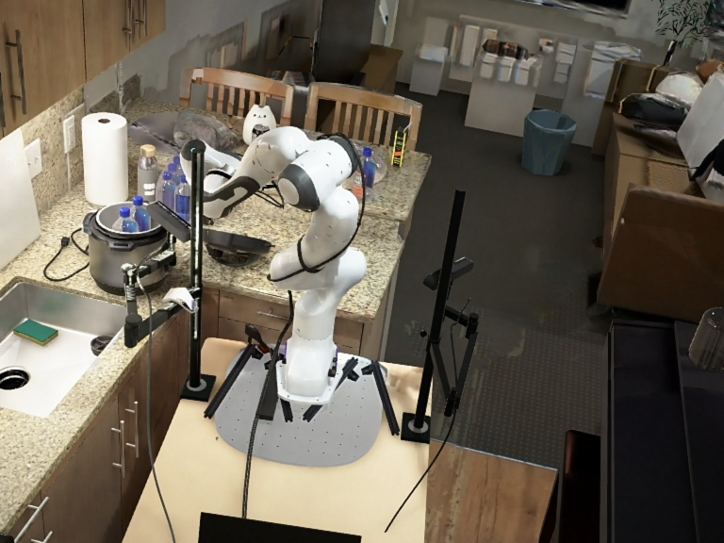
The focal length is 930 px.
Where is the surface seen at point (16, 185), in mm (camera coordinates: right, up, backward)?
(-1040, 260, -2790)

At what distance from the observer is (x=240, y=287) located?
284.1 centimetres

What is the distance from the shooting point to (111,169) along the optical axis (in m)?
3.11

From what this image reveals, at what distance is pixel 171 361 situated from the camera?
9.508 feet

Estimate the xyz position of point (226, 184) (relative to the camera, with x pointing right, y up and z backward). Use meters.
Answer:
(-0.342, 0.221, -2.346)

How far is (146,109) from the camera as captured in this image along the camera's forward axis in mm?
3607

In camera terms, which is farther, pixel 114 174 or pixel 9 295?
pixel 114 174

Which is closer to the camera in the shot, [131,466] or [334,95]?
[131,466]

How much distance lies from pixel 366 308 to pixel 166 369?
2.127 feet

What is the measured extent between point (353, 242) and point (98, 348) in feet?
3.01

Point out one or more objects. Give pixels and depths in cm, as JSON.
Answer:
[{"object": "chair", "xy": [248, 80], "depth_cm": 377.0}, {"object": "paper towel roll", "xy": [110, 157], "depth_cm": 308.3}, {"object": "green sponge", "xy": [47, 333], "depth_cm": 275.2}, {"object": "black cooker lid", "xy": [222, 240], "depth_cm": 281.8}]

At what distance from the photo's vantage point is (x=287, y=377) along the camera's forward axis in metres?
2.48

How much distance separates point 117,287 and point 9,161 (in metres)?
0.50

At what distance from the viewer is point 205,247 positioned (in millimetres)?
3016

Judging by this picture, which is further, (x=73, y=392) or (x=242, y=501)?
(x=73, y=392)

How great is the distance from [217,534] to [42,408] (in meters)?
0.85

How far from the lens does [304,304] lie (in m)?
2.46

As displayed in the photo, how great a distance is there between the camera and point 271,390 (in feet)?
8.23
